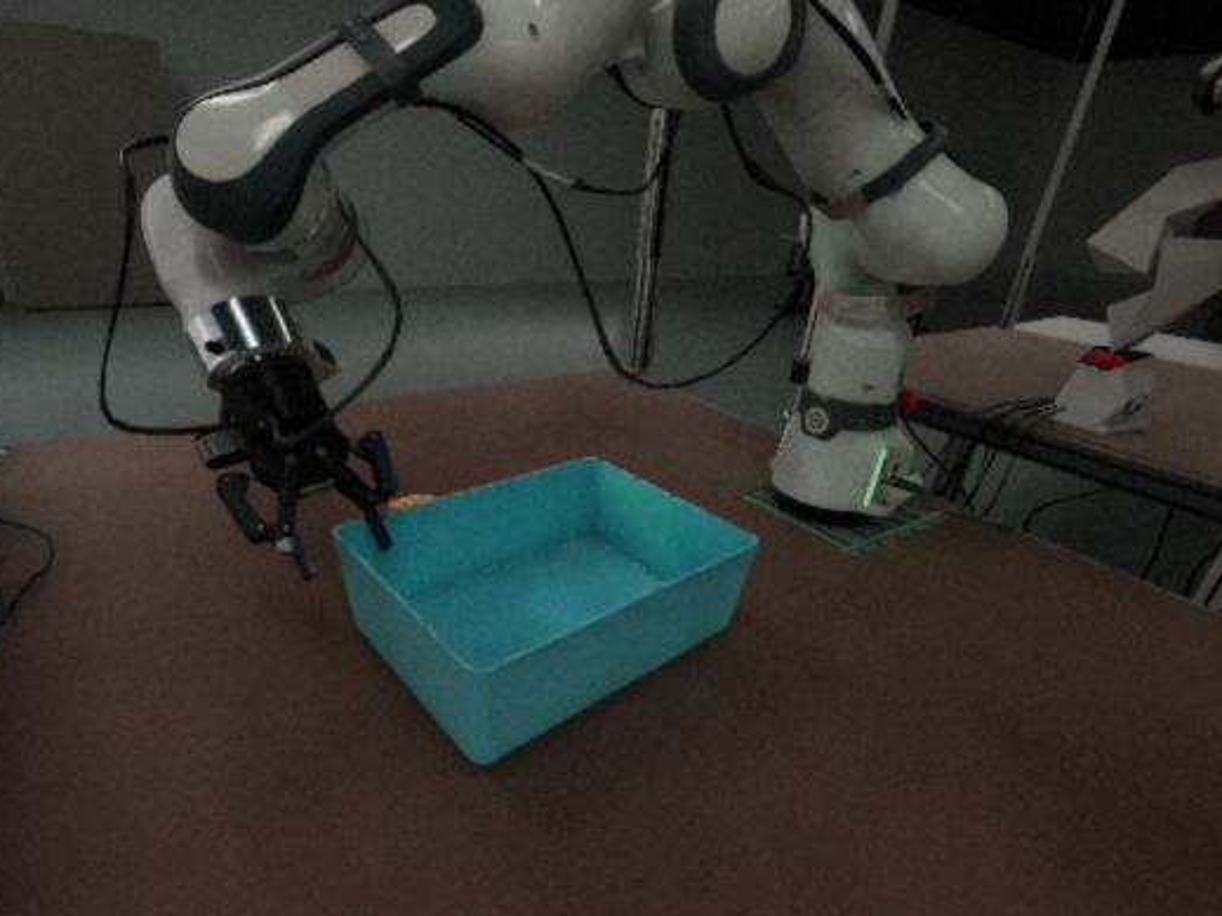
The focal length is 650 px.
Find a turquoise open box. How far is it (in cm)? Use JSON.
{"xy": [519, 660], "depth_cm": 44.3}
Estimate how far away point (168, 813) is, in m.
0.435
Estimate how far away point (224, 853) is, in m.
0.412
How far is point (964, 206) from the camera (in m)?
0.642
